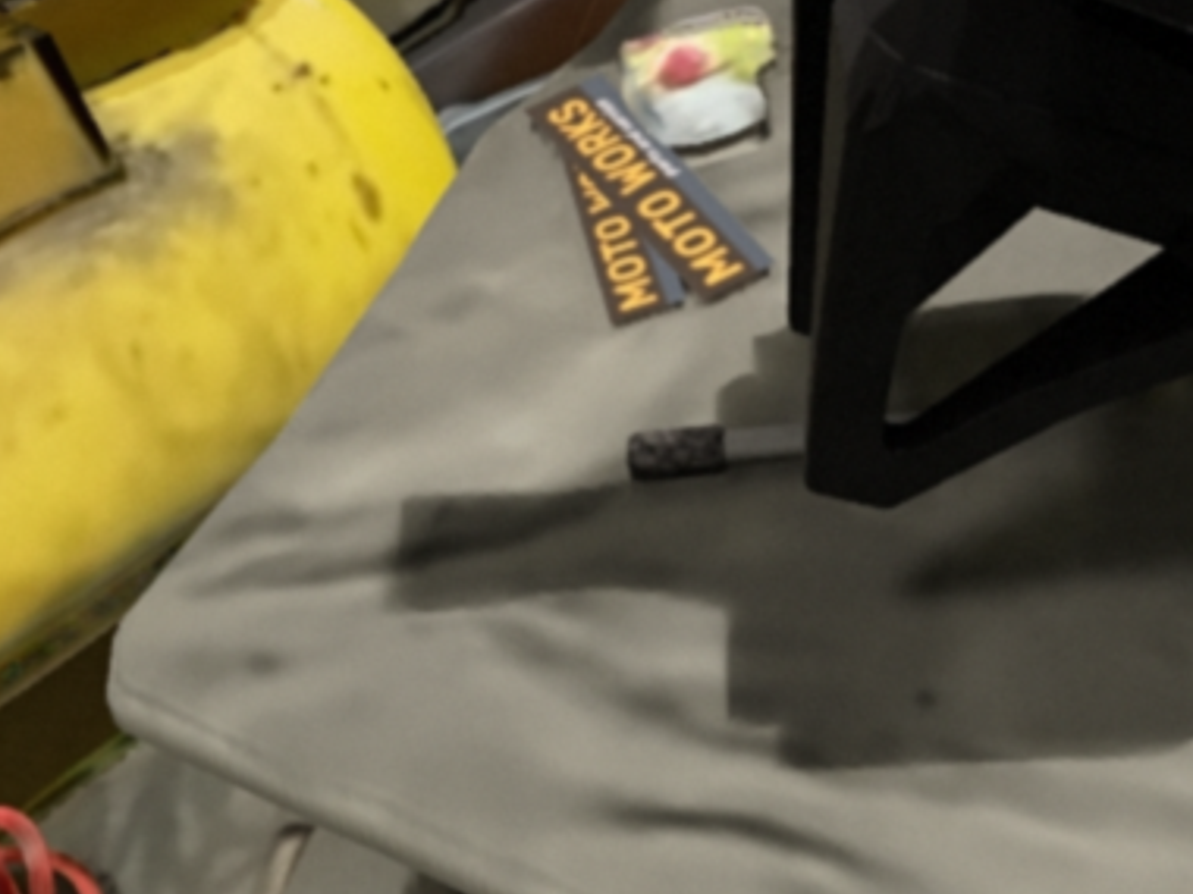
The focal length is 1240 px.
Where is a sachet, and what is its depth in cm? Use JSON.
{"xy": [692, 58], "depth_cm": 33.7}
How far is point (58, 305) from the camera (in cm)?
48.7
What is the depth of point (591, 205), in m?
0.310
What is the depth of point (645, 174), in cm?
31.2
